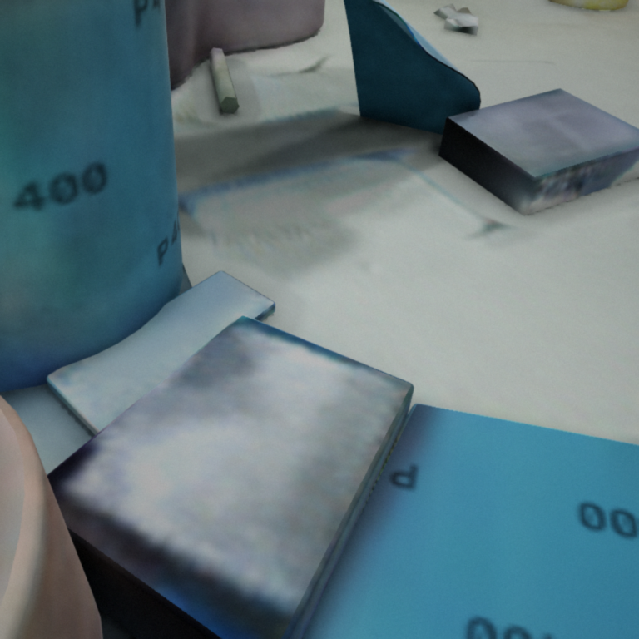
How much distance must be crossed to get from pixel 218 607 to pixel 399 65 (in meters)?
0.338

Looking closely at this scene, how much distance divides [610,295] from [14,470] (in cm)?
26.7

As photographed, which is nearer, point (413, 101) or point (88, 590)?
point (88, 590)

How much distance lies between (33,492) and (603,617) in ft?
0.470

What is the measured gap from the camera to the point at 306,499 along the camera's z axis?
0.581ft

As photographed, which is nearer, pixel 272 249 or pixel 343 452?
pixel 343 452

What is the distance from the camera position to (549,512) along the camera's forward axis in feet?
0.649

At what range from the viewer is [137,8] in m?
0.199

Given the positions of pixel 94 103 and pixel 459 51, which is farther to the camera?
pixel 459 51

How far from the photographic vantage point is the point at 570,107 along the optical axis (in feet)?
1.342

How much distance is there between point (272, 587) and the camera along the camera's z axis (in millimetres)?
154

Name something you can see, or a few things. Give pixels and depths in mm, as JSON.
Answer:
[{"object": "sanding block", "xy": [567, 136], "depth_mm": 378}]

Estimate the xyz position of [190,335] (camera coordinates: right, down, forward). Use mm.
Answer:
(-49, 6, 257)

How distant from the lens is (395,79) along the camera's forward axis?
40.9 centimetres

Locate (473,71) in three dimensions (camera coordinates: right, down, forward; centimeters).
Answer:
(11.6, -18.6, 51.1)

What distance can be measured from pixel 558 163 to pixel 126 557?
29.3 cm

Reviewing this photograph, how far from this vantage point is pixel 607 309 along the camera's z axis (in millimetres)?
297

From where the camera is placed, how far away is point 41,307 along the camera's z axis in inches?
8.71
